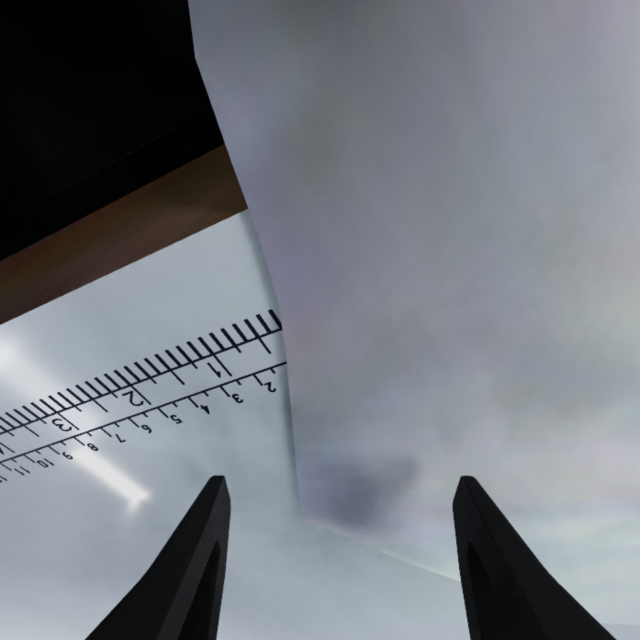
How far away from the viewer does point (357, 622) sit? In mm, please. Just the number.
223
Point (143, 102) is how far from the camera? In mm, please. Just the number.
810
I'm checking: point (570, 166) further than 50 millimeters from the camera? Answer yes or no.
Yes.
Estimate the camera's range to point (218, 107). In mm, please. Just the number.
80
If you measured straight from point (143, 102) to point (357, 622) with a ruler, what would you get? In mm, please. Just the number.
821
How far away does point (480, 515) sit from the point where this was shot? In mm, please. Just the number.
102
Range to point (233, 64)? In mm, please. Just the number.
77
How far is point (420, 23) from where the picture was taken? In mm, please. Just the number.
73
